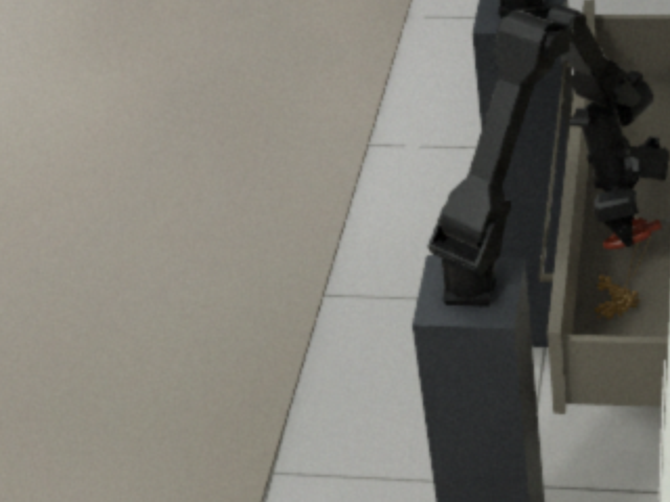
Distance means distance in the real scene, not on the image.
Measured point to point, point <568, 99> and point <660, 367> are 2.3 feet apart.
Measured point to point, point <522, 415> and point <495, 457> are 0.3 feet apart.
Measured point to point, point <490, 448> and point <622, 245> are 1.2 feet apart.
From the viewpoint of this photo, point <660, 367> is 9.1 feet away.
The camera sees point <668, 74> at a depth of 11.0 feet.
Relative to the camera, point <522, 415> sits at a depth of 9.3 feet.
